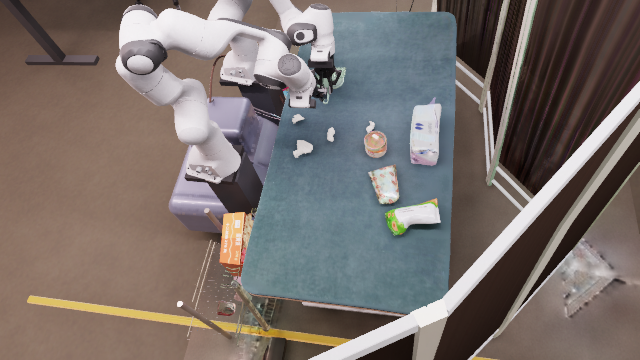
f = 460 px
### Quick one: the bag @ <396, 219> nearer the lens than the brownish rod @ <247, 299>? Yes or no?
yes

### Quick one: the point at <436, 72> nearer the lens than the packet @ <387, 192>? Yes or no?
no

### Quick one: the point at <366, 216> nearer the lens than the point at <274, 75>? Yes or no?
no

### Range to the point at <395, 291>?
1.52 meters

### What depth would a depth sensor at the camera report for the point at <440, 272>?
1.53 meters

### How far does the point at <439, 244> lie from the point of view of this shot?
1.58 meters

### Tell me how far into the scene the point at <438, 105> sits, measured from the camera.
1.73 meters

